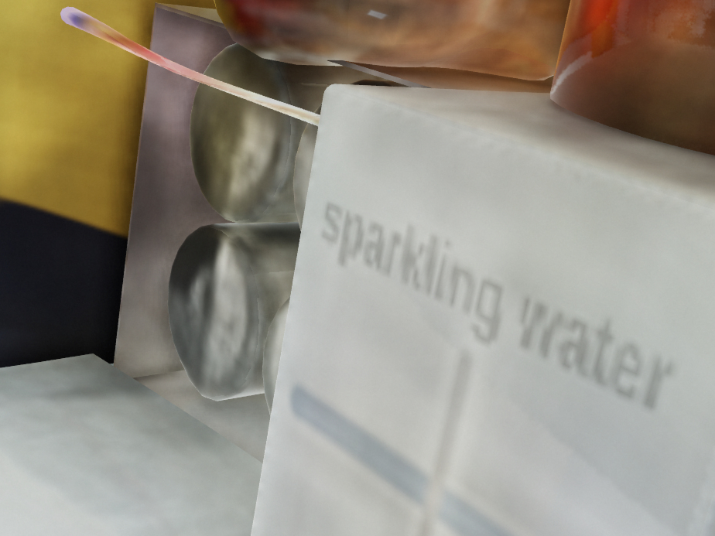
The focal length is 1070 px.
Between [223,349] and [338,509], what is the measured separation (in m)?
0.115

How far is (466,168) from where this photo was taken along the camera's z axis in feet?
0.494

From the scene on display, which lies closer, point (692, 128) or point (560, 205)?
point (560, 205)

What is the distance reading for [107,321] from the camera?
31.5 cm

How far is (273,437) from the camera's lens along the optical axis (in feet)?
0.615

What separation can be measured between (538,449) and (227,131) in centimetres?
15.6

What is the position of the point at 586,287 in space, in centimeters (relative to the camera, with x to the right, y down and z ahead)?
(2.9, 0.2, 13.7)

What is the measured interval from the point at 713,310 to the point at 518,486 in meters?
0.039

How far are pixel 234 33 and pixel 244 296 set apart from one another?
75 millimetres

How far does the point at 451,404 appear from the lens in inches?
6.14

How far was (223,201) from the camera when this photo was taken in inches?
11.03

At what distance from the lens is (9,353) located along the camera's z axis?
296 mm

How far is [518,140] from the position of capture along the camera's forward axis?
0.147 meters

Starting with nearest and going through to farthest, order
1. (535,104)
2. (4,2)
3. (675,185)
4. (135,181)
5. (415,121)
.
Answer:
(675,185) → (415,121) → (535,104) → (4,2) → (135,181)

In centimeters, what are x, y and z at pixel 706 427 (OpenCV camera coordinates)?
(4.1, 1.9, 12.7)

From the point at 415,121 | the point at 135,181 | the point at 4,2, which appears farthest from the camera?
the point at 135,181

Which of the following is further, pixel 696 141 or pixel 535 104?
pixel 535 104

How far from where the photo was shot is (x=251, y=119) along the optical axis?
269 mm

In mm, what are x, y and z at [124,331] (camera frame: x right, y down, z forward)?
(-67, 18, 304)

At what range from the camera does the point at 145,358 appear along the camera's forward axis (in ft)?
1.024

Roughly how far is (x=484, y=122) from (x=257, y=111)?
119 mm

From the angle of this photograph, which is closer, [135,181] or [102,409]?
[102,409]

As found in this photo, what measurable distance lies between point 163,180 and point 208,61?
0.035 meters
